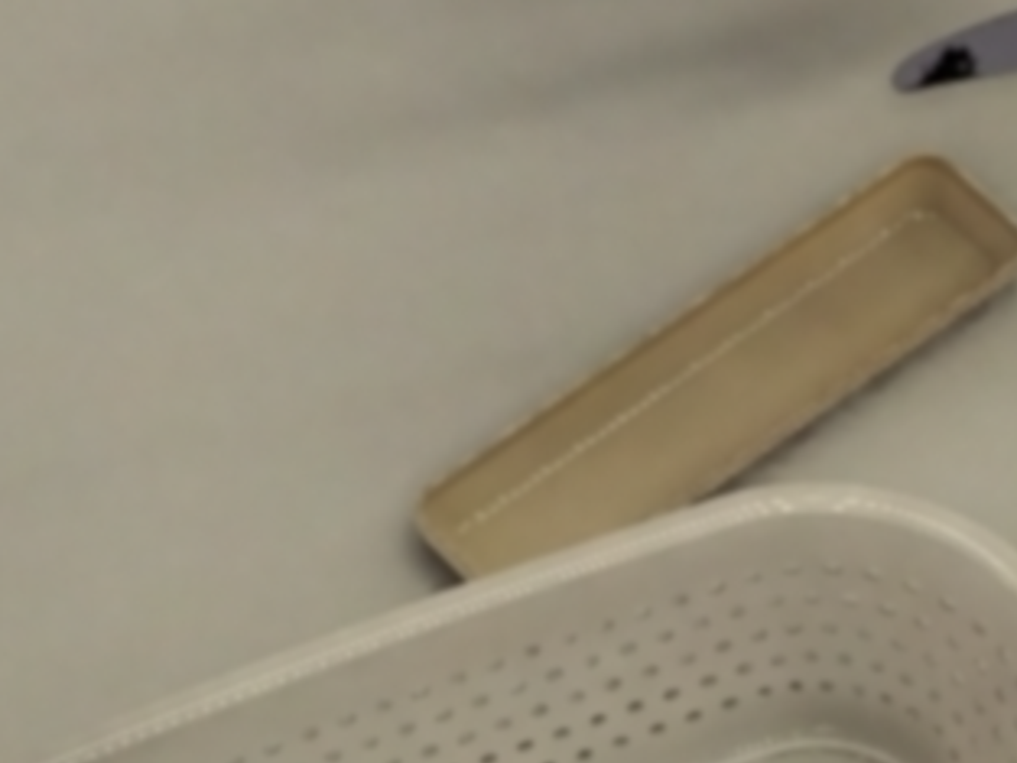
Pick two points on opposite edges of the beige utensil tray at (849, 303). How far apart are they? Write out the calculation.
Real span ≈ 20.1 cm
Opposite edges: (455, 566), (990, 197)
Apparent span = √((990 - 455)² + (566 - 197)²) = 650 px
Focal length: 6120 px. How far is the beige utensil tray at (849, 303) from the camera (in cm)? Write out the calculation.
Depth = focal length × real span / apparent span = 6120 × 20.1 / 650 = 189.2 cm
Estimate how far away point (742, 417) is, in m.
1.786
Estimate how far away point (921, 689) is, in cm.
169.9
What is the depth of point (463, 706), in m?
1.670
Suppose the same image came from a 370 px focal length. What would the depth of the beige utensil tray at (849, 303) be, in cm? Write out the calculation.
Depth = focal length × real span / apparent span = 370 × 20.1 / 650 = 11.4 cm
